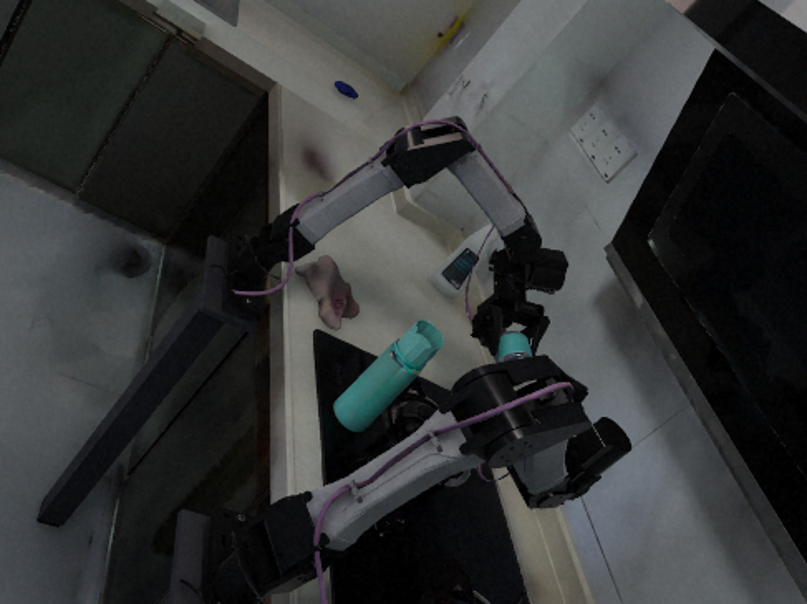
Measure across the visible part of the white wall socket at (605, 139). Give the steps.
Physical span ≈ 9.8 cm
Edge pixels: (586, 155), (619, 129)
Span in the image = √((619 - 586)² + (155 - 129)²) = 42 px
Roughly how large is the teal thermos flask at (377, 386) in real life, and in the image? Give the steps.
Physical span ≈ 23.1 cm
Edge pixels: (341, 423), (437, 327)
Span in the image = √((437 - 341)² + (423 - 327)²) = 136 px
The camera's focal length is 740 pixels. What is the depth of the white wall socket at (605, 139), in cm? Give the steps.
Distance = focal length × physical span / span in the image = 740 × 9.8 / 42 = 172.7 cm
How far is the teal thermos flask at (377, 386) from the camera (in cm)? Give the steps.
Distance = focal length × physical span / span in the image = 740 × 23.1 / 136 = 125.7 cm
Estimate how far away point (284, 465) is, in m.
1.133
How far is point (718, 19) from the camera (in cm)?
105.5
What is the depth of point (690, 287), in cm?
121.1
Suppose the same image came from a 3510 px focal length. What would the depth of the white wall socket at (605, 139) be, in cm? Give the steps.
Distance = focal length × physical span / span in the image = 3510 × 9.8 / 42 = 819.0 cm
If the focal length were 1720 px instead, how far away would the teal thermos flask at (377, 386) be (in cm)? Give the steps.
Distance = focal length × physical span / span in the image = 1720 × 23.1 / 136 = 292.1 cm
